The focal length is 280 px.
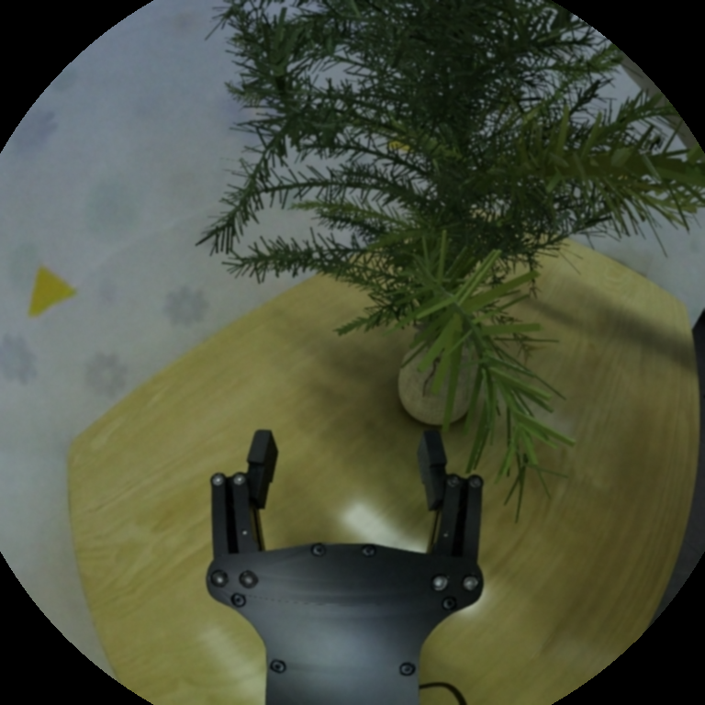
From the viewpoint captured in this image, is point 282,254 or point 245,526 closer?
point 245,526

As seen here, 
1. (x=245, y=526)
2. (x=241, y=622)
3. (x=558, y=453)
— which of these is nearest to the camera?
(x=245, y=526)

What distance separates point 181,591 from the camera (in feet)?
0.457

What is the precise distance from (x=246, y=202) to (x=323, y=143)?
0.139ft

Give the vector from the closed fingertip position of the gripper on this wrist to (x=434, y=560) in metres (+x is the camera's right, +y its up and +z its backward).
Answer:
(0.029, -0.024, 0.053)

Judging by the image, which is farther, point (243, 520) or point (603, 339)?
point (603, 339)

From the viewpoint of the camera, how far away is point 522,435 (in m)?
0.023

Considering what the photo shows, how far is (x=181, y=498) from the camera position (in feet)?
0.665

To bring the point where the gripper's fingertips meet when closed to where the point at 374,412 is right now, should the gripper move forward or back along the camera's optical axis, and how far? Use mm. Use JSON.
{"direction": "forward", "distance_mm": 125}

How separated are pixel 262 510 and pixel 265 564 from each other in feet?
0.482

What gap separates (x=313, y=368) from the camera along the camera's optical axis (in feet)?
0.973

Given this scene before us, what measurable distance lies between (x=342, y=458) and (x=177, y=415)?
0.662 ft

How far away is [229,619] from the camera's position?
12.7 centimetres

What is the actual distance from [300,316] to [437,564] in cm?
33.3

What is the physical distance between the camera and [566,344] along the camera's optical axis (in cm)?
26.5

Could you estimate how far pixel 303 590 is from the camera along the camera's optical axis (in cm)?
6.2

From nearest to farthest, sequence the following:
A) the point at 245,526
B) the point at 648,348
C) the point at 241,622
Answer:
the point at 245,526 → the point at 241,622 → the point at 648,348

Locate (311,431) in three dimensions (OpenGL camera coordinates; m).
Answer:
(-0.037, -0.072, -0.243)

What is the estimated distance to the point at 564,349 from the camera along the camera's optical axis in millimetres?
261

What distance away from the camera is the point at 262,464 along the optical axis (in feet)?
0.347

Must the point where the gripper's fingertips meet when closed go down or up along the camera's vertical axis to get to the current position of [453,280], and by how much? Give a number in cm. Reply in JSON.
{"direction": "up", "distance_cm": 5.6}

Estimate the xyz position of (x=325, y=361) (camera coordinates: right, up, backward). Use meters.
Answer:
(-0.029, -0.009, -0.302)

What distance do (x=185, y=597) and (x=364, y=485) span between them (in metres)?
0.188

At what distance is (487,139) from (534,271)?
0.583 ft

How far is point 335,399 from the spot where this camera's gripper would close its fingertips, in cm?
14.2

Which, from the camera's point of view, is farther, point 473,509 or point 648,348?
point 648,348

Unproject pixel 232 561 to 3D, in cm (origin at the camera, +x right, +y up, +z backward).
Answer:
(-3.9, -6.9, -6.8)
